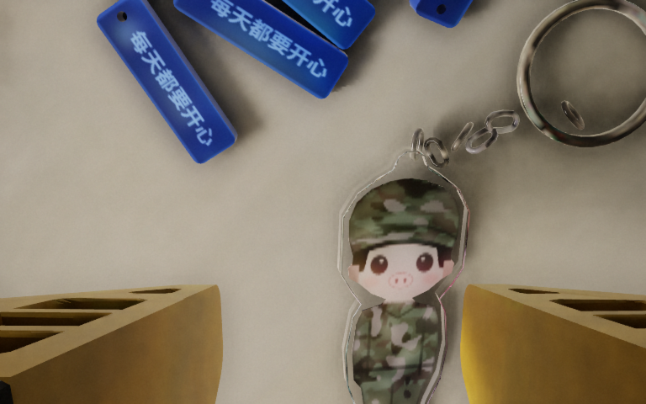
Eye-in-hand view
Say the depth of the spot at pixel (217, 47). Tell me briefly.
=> The depth of the spot at pixel (217, 47) is 4.4 inches.
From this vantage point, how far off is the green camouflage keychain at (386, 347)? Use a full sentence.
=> Measured from the camera, the green camouflage keychain at (386, 347) is 4.9 inches away.
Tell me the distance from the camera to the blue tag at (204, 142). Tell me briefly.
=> The blue tag at (204, 142) sits 4.5 inches from the camera.
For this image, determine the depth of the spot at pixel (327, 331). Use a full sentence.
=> The estimated depth of the spot at pixel (327, 331) from the camera is 5.1 inches.
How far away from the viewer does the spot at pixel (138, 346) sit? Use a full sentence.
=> The range from the camera to the spot at pixel (138, 346) is 2.4 inches.
